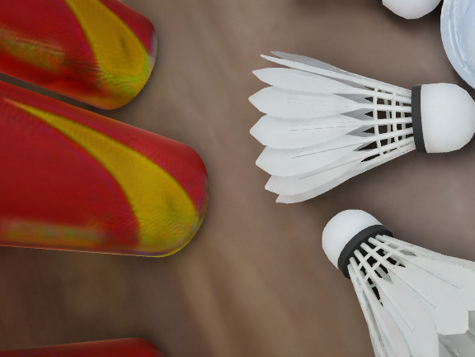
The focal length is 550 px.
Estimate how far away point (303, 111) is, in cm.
20.4
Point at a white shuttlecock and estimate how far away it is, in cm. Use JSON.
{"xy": [473, 311], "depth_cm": 20.2}
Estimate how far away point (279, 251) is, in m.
0.252
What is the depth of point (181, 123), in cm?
29.5
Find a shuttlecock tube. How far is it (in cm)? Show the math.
Location: (125, 192)
Opposite edges: (94, 252), (104, 116)
Apparent size = √((104 - 94)² + (252 - 116)²) = 136 px
Physical size ≈ 6.0 cm
Distance = focal length × physical size / apparent size = 550 × 6.0 / 136 = 24.3 cm
